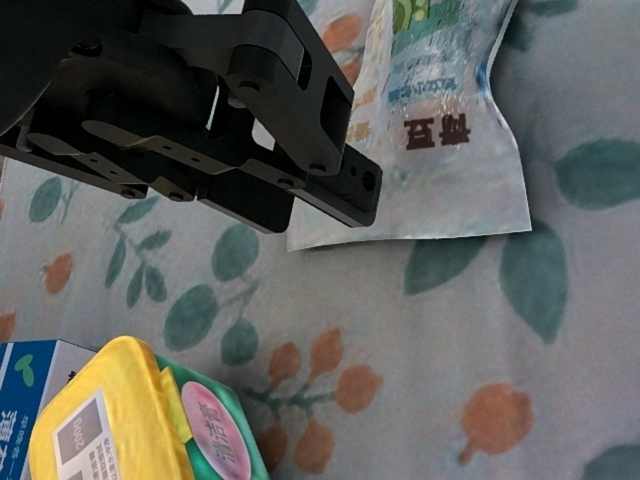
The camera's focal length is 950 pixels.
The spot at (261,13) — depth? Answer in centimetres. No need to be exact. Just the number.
22
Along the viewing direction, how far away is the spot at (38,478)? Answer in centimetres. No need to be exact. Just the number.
37
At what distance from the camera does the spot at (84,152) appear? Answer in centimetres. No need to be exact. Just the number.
27
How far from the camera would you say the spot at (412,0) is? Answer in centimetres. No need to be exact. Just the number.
38
